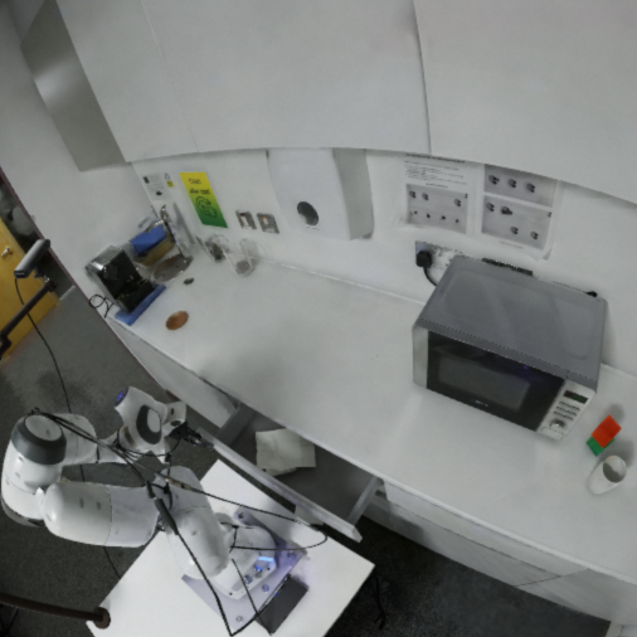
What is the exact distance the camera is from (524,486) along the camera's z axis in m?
0.70

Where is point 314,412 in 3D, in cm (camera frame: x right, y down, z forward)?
(-1.3, 25.9, 98.2)

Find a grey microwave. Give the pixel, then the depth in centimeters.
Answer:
[500, 338], 71.0 centimeters

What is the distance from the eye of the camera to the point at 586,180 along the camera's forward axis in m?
0.38

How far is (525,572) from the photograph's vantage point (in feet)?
2.65

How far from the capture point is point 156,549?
90.6 centimetres

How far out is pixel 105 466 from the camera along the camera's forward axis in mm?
2019

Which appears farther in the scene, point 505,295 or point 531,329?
point 505,295

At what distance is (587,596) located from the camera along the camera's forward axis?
67.9 cm

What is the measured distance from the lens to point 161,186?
1.61 metres

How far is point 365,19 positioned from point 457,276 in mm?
633

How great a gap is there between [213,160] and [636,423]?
5.416ft

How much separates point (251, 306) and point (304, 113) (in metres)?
0.87

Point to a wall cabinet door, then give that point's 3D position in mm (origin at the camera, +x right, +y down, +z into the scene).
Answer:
(113,39), at (-535, -750, 657)

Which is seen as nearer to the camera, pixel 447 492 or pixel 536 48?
pixel 536 48

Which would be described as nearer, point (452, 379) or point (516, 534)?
point (516, 534)

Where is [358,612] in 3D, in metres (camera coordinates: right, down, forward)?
(0.171, 1.272, 1.208)

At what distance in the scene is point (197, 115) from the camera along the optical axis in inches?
28.88

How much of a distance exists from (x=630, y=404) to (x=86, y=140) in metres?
2.06
